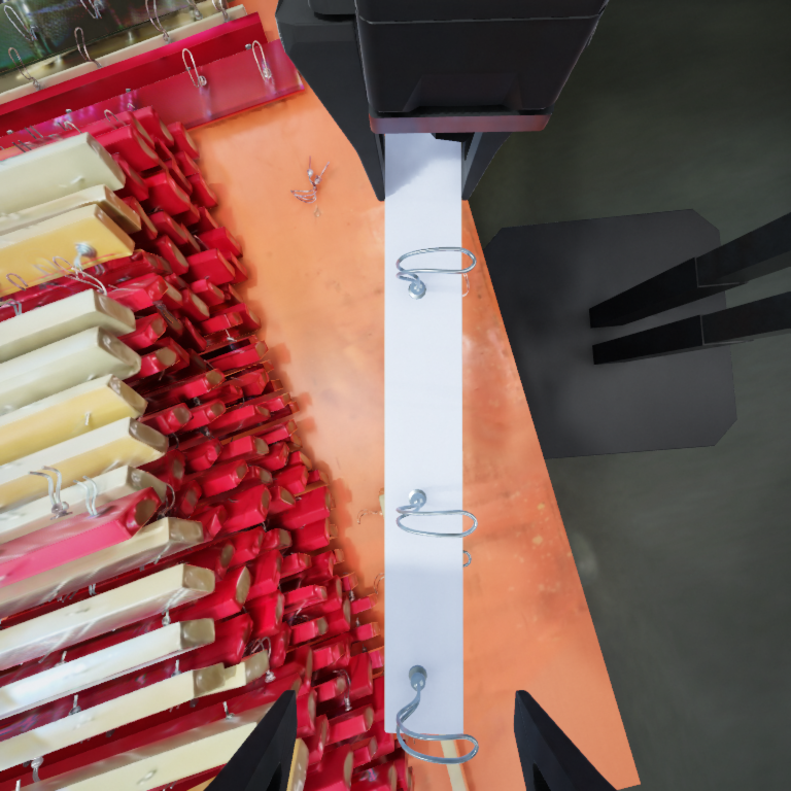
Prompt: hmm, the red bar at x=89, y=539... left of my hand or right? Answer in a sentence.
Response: That's left.

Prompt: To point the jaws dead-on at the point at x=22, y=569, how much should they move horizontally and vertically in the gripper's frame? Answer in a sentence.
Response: It's 8.6 in left and 1.1 in down.

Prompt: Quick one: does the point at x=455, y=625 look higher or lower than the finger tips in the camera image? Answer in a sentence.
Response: In the camera image, the point at x=455, y=625 appears higher than the finger tips.

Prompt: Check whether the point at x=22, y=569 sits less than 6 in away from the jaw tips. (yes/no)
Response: no

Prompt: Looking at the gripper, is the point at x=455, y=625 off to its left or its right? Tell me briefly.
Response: Right.

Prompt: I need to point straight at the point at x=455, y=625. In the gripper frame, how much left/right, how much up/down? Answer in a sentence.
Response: Shift 0.9 in right and 0.7 in down.

